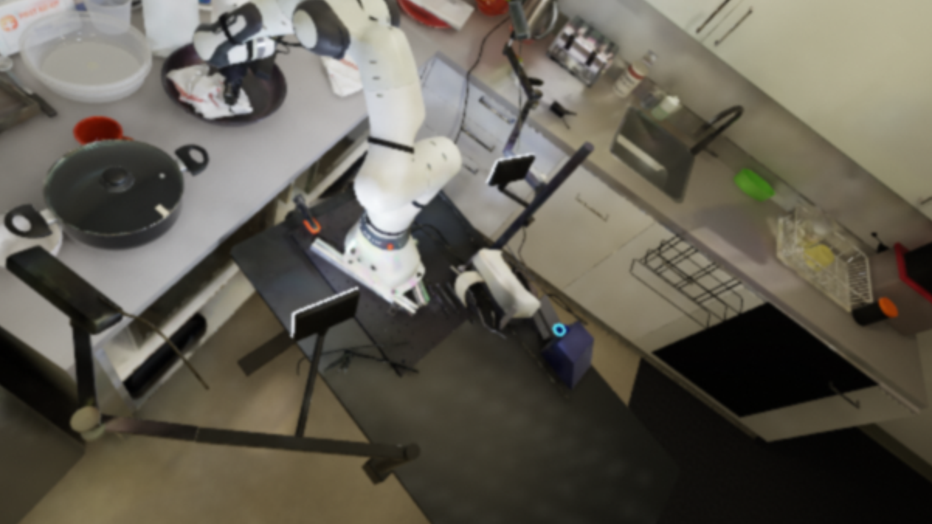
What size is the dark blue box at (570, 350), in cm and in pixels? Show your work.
True span ≈ 14.2 cm
Endpoints: (551, 367), (590, 333)
Apparent span = √((590 - 551)² + (367 - 333)²) = 52 px
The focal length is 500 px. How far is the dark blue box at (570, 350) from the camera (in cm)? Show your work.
Depth = focal length · true span / apparent span = 500 · 14.2 / 52 = 136.5 cm
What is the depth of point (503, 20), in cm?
226.1
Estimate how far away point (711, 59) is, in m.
2.168
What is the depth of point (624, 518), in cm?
125.3
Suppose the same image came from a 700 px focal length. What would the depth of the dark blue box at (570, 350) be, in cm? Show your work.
Depth = focal length · true span / apparent span = 700 · 14.2 / 52 = 191.2 cm
